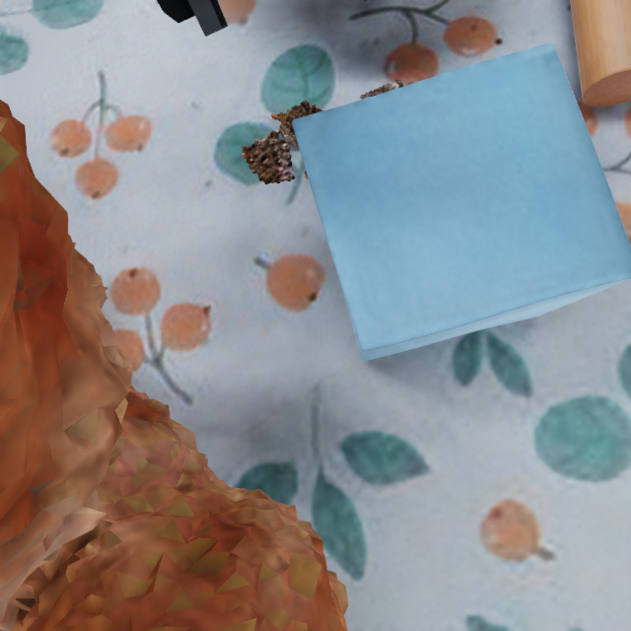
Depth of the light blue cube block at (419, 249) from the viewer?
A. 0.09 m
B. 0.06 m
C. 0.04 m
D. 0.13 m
D
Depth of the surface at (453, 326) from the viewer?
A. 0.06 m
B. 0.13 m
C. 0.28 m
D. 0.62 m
B
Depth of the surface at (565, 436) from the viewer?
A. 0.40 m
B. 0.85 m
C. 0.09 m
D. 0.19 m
D
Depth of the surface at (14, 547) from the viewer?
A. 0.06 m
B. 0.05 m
A
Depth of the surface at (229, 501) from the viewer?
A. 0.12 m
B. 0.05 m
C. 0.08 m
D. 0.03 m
A
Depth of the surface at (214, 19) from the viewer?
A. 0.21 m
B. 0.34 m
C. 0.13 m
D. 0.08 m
C
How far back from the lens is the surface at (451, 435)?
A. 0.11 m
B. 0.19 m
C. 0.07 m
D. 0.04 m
B
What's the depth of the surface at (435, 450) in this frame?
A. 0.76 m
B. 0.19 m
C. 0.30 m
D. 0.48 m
B
